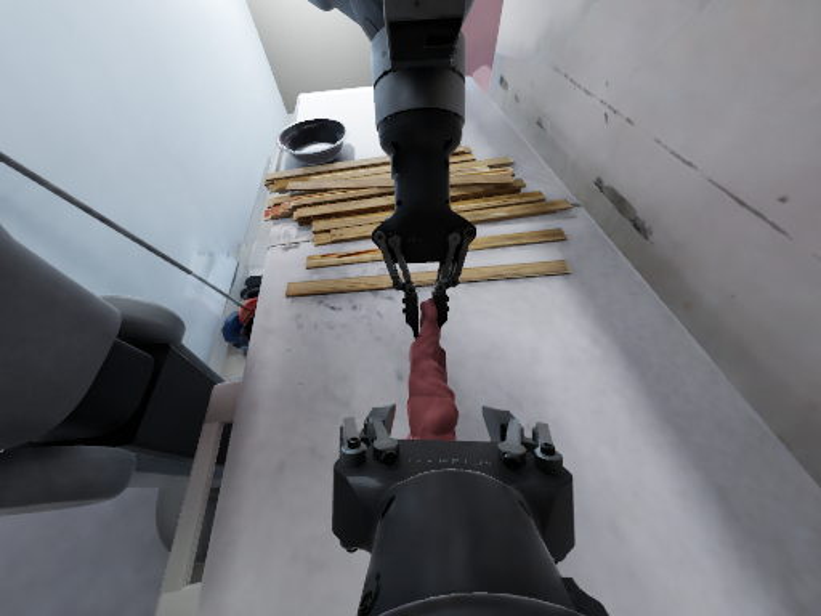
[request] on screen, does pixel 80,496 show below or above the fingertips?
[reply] below
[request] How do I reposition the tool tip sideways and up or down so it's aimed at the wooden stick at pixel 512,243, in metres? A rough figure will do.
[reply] 0.16 m right, 0.23 m up
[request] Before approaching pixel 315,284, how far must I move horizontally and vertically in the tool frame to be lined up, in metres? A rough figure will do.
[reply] 0.21 m left, 0.14 m up
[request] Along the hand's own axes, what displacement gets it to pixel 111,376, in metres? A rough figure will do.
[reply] 0.42 m left, 0.00 m up, 0.10 m forward
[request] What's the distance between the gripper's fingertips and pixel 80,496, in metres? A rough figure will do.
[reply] 0.43 m
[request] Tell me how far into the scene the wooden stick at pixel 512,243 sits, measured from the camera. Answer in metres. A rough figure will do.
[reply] 0.51 m
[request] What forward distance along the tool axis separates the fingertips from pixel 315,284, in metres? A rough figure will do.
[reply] 0.23 m
